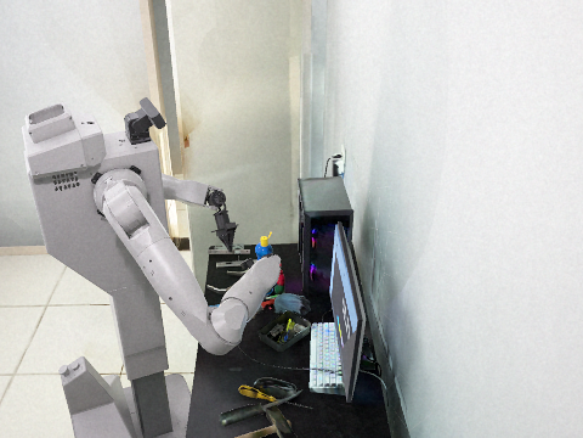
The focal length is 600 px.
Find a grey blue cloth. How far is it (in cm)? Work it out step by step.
Pixel: (281, 302)
Endpoints: (274, 302), (309, 306)
Span in the image = √((309 − 274)² + (306 − 302)²) = 35 px
True span ≈ 13.1 cm
Depth = focal length × true span ÷ span in the image = 600 × 13.1 ÷ 35 = 224.6 cm
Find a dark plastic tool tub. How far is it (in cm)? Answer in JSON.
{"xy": [283, 318], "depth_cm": 213.2}
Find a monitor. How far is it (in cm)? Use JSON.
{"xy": [341, 279], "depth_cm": 182.4}
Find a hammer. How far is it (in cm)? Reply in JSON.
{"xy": [279, 427], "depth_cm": 170.2}
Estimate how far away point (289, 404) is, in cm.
181.5
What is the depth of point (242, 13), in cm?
294.3
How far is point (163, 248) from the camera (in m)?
1.613
